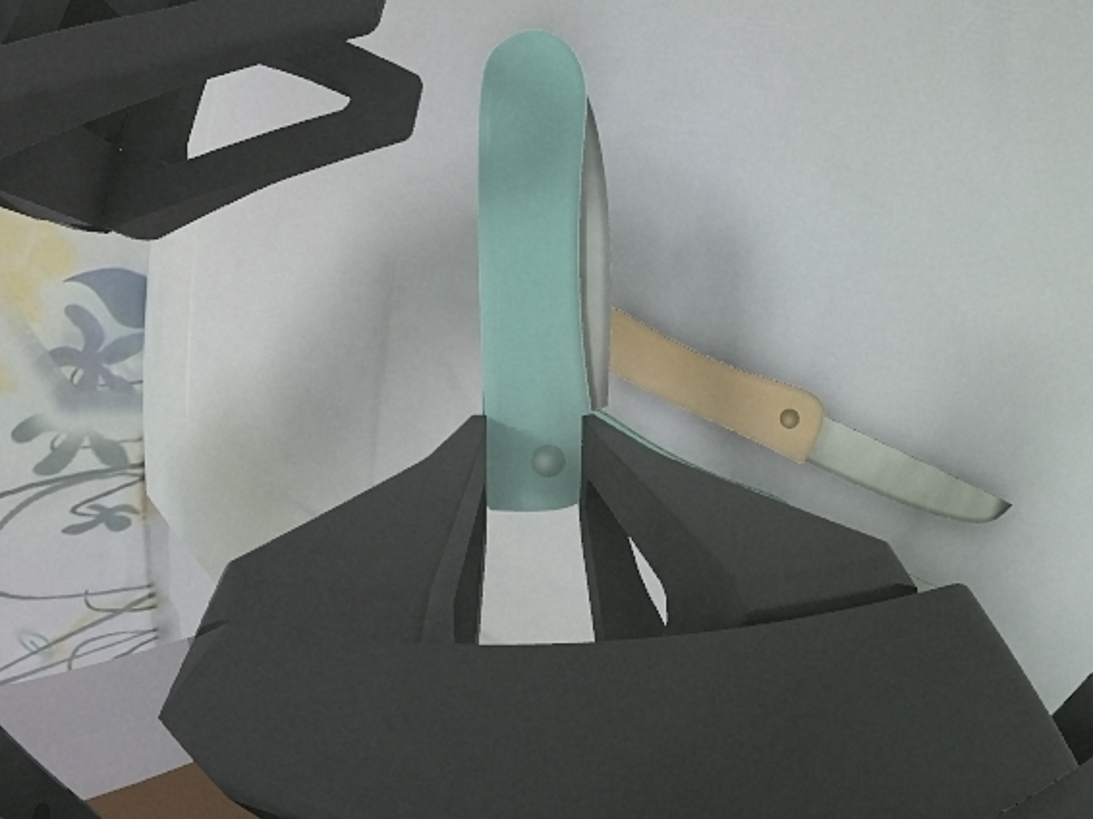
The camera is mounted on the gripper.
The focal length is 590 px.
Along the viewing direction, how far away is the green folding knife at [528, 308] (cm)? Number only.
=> 11.4
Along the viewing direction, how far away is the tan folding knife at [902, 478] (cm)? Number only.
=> 15.4
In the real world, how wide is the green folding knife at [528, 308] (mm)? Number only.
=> 26
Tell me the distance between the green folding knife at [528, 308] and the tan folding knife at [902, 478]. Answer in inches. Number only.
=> 5.5
